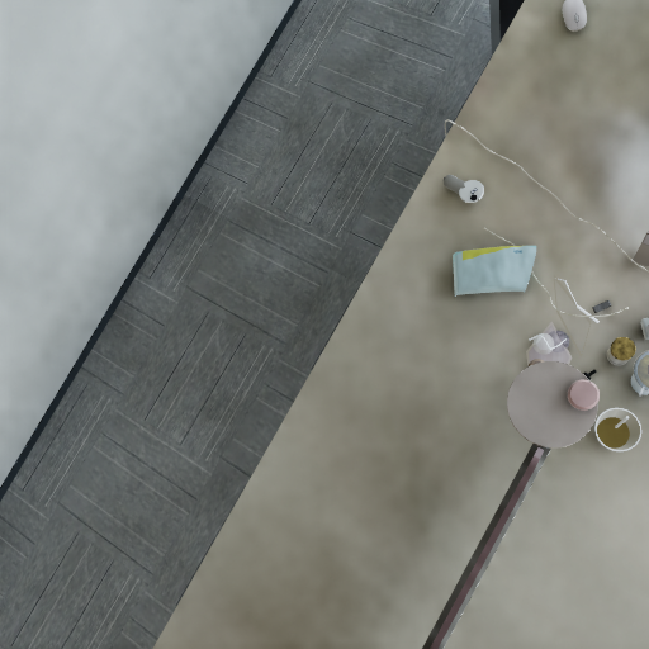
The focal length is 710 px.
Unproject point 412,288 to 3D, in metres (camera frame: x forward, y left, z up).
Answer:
(1.891, -0.233, 0.096)

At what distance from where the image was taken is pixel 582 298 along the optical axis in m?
1.777

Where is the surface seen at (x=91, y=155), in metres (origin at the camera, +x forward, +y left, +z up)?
(2.439, 0.795, 0.578)

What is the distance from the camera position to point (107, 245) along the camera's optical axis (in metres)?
2.729

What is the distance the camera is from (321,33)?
301.5 cm

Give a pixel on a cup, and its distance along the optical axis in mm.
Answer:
(611, 422), 1646 mm

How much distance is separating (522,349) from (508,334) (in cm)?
5.1

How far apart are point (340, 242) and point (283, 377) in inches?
22.29

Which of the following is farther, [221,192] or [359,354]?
[221,192]

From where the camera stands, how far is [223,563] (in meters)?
1.851

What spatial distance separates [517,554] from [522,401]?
0.376 meters

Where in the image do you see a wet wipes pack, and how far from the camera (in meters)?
(467, 264), 1.806 meters

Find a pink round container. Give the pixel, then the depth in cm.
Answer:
[588, 391], 155.7 cm

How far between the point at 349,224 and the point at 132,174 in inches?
33.08

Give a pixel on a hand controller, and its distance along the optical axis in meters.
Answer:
(469,186), 1.875 meters

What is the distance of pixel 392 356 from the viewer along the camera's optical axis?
186.3 centimetres

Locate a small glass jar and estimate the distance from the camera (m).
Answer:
(620,355), 1.645 m

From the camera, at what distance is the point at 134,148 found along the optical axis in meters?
2.611

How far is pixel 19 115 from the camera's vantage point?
211.1 cm

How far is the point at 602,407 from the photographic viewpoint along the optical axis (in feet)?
5.605

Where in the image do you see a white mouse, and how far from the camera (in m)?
[576,18], 1.917 m

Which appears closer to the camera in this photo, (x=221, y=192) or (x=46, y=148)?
(x=46, y=148)
